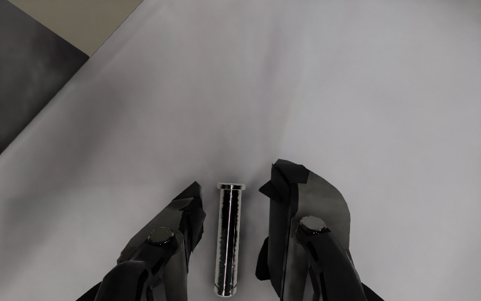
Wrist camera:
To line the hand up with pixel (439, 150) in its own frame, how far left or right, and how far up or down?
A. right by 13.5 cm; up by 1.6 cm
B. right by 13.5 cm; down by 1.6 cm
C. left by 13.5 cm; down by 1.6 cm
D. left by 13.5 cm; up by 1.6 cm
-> A
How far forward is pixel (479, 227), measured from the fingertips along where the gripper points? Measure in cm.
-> 1.1 cm
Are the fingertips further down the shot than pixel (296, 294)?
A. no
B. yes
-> A
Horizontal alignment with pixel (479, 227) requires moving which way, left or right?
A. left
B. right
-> B
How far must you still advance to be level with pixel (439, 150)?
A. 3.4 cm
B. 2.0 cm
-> A
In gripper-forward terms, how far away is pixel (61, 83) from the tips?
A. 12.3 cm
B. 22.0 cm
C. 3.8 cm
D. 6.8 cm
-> C
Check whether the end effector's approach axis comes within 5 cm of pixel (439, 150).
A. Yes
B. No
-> B
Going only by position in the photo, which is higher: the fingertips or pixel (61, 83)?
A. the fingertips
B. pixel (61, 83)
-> B
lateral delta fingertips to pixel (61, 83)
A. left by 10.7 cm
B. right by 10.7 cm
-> A
